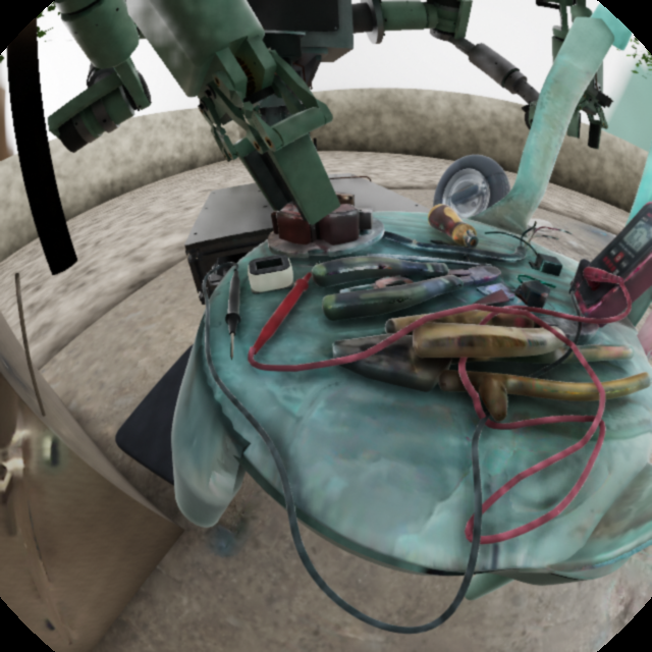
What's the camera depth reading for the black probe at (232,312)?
17.9 cm
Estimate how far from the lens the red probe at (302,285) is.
20.5 cm
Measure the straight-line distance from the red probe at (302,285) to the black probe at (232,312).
5.3 cm
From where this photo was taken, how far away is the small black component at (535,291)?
18.1 cm
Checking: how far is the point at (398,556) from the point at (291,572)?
44.4 cm
